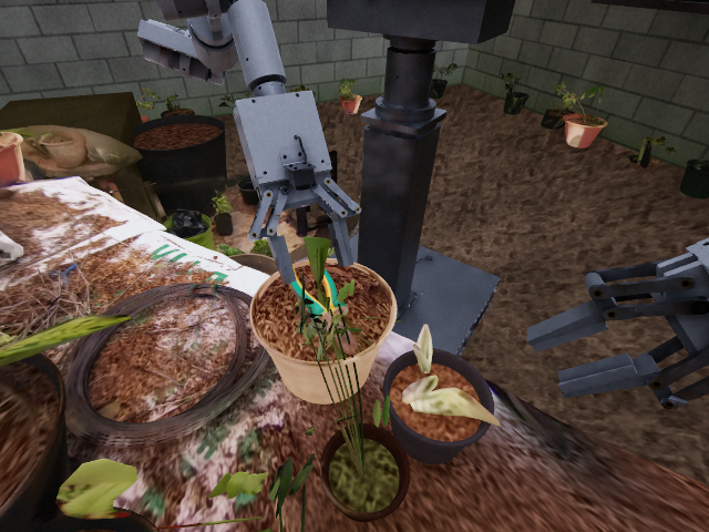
The potted plant seen at <83, 486> — depth?
Maybe 20.3 centimeters.
Can you tell how far the spot at <264, 181> is from the camera?
40.4 centimeters from the camera.
depth from camera for the herb pot seen at <373, 464>
The depth is 42.2 centimeters.
Under 30 centimeters from the camera, the wire coil seen at <153, 436>? (Y/N)
N
What's the distance between the pale green cutting seen at <451, 407> and the wire coil seen at <153, 436>?
38.0 centimeters
Distance, the potted plant seen at <83, 486> to the spot at <264, 181>?
Estimated: 30.3 centimeters.
Next: depth of the spot at <195, 227> minus depth of the spot at <376, 269>.
72.5 centimeters farther.
Report the point-to-point distance between the herb pot seen at <373, 464> and the spot at <404, 212>.
Best guess: 62.2 centimeters.
